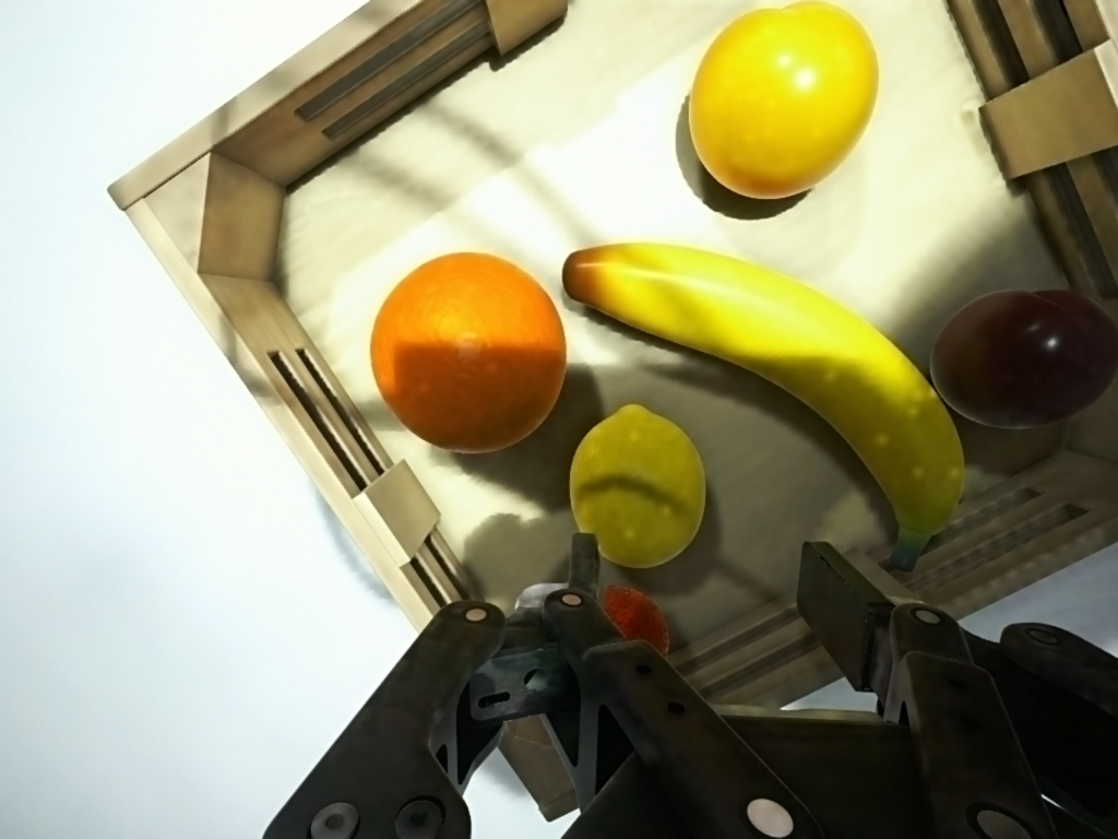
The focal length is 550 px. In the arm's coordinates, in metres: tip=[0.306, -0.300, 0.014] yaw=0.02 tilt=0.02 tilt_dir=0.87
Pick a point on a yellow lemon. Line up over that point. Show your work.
Yellow lemon: at (663, 476)
Where the gripper would land: (672, 520)
Offset right in the picture ≈ -0.005 m
Offset up in the picture ≈ 0.016 m
Picture right, in the arm's axes = (cos(yaw), sin(yaw)) = (cos(0.02), sin(0.02)) = (1.000, 0.020)
Picture up, in the arm's axes = (-sin(yaw), cos(yaw)) = (-0.020, 1.000)
Move = offset right × picture right + offset up × picture up = -0.005 × (1.000, 0.020) + 0.016 × (-0.020, 1.000) = (-0.005, 0.016) m
New position = tip + move = (0.306, -0.300) + (-0.005, 0.016) = (0.301, -0.284) m
Distance to move = √((-0.005)² + 0.016²) = 0.017 m
Lined up before the move (within 0.02 m)? 0.017 < 0.02, so yes
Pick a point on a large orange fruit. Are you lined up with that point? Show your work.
Large orange fruit: at (438, 341)
Where the gripper would land: (672, 520)
Offset right in the picture ≈ -0.079 m
Offset up in the picture ≈ 0.062 m
Picture right, in the arm's axes = (cos(yaw), sin(yaw)) = (cos(0.02), sin(0.02)) = (1.000, 0.020)
Picture up, in the arm's axes = (-sin(yaw), cos(yaw)) = (-0.020, 1.000)
Move = offset right × picture right + offset up × picture up = -0.079 × (1.000, 0.020) + 0.062 × (-0.020, 1.000) = (-0.080, 0.060) m
New position = tip + move = (0.306, -0.300) + (-0.080, 0.060) = (0.226, -0.240) m
Distance to move = √((-0.080)² + 0.060²) = 0.100 m
Lined up (within 0.02 m)? 0.100 ≥ 0.02, so no
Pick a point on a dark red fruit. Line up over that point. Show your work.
Dark red fruit: at (1026, 355)
Where the gripper would land: (672, 520)
Offset right in the picture ≈ 0.115 m
Offset up in the picture ≈ 0.062 m
Picture right, in the arm's axes = (cos(yaw), sin(yaw)) = (cos(0.02), sin(0.02)) = (1.000, 0.020)
Picture up, in the arm's axes = (-sin(yaw), cos(yaw)) = (-0.020, 1.000)
Move = offset right × picture right + offset up × picture up = 0.115 × (1.000, 0.020) + 0.062 × (-0.020, 1.000) = (0.114, 0.064) m
New position = tip + move = (0.306, -0.300) + (0.114, 0.064) = (0.420, -0.236) m
Distance to move = √(0.114² + 0.064²) = 0.131 m
Lined up before the move (within 0.02 m)? 0.131 ≥ 0.02, so no
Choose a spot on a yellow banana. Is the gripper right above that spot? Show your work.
Yellow banana: at (788, 323)
Where the gripper would land: (672, 520)
Offset right in the picture ≈ 0.039 m
Offset up in the picture ≈ 0.070 m
Picture right, in the arm's axes = (cos(yaw), sin(yaw)) = (cos(0.02), sin(0.02)) = (1.000, 0.020)
Picture up, in the arm's axes = (-sin(yaw), cos(yaw)) = (-0.020, 1.000)
Move = offset right × picture right + offset up × picture up = 0.039 × (1.000, 0.020) + 0.070 × (-0.020, 1.000) = (0.038, 0.071) m
New position = tip + move = (0.306, -0.300) + (0.038, 0.071) = (0.344, -0.229) m
Distance to move = √(0.038² + 0.071²) = 0.081 m
Lined up (within 0.02 m)? 0.081 ≥ 0.02, so no
